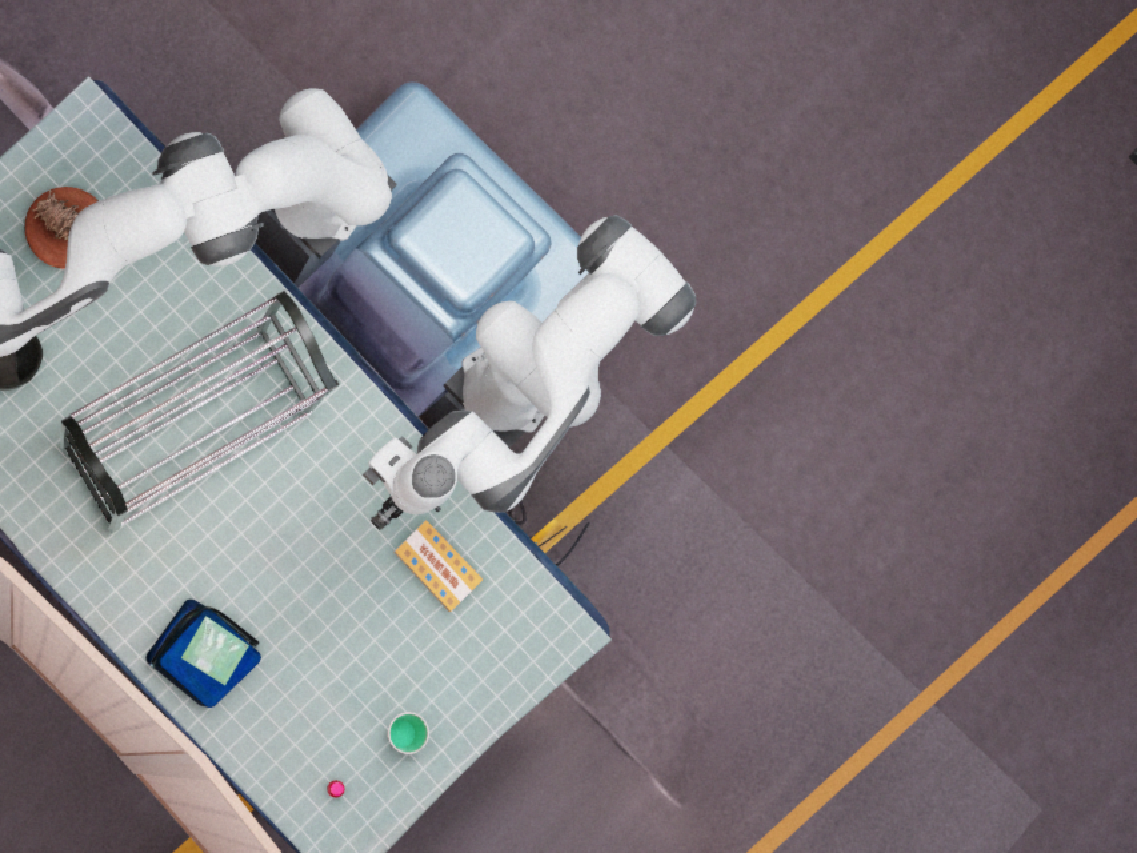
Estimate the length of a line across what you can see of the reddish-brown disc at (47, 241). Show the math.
Real span ≈ 12.8 cm
Edges: (32, 202), (57, 267)
Apparent span = √((57 − 32)² + (267 − 202)²) = 70 px
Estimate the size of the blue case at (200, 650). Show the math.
Real span ≈ 16.6 cm
Edges: (168, 624), (239, 681)
Apparent span = √((239 − 168)² + (681 − 624)²) = 91 px
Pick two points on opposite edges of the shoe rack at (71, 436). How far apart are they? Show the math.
Real span ≈ 48.7 cm
Edges: (82, 478), (317, 342)
Apparent span = √((317 − 82)² + (478 − 342)²) = 272 px
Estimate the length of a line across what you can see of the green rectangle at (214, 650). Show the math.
Real span ≈ 9.2 cm
Edges: (193, 637), (237, 664)
Apparent span = √((237 − 193)² + (664 − 637)²) = 52 px
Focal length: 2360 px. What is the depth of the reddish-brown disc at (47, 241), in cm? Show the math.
Depth = focal length × real span ÷ apparent span = 2360 × 12.8 ÷ 70 = 431.5 cm
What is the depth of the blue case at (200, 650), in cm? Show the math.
Depth = focal length × real span ÷ apparent span = 2360 × 16.6 ÷ 91 = 430.5 cm
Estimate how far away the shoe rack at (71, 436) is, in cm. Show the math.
Depth = focal length × real span ÷ apparent span = 2360 × 48.7 ÷ 272 = 422.5 cm
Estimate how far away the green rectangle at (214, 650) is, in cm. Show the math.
Depth = focal length × real span ÷ apparent span = 2360 × 9.2 ÷ 52 = 417.5 cm
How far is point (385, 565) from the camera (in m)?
4.36
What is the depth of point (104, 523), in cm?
427.1
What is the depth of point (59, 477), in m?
4.27
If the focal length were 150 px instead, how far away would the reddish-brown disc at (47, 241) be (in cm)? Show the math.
Depth = focal length × real span ÷ apparent span = 150 × 12.8 ÷ 70 = 27.4 cm
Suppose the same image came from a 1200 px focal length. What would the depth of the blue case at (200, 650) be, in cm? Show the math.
Depth = focal length × real span ÷ apparent span = 1200 × 16.6 ÷ 91 = 218.9 cm
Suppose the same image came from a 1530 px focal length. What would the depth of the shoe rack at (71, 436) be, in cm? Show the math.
Depth = focal length × real span ÷ apparent span = 1530 × 48.7 ÷ 272 = 273.9 cm
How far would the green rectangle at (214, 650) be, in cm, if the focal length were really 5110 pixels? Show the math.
Depth = focal length × real span ÷ apparent span = 5110 × 9.2 ÷ 52 = 904.1 cm
